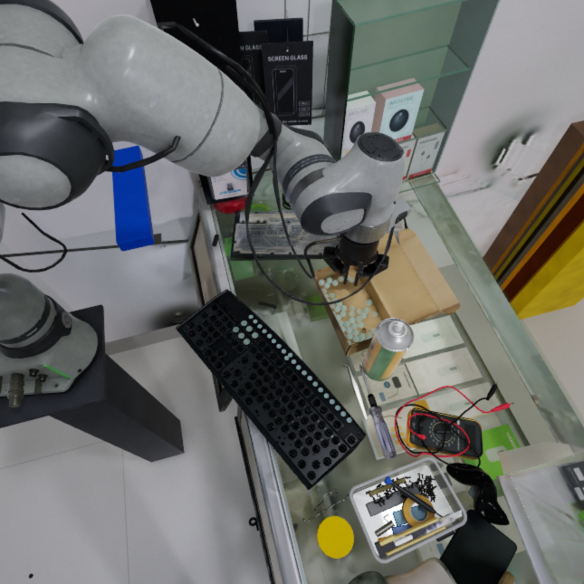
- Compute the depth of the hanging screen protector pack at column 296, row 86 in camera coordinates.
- roughly 83 cm
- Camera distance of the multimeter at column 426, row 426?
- roughly 74 cm
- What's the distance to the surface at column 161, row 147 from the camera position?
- roughly 41 cm
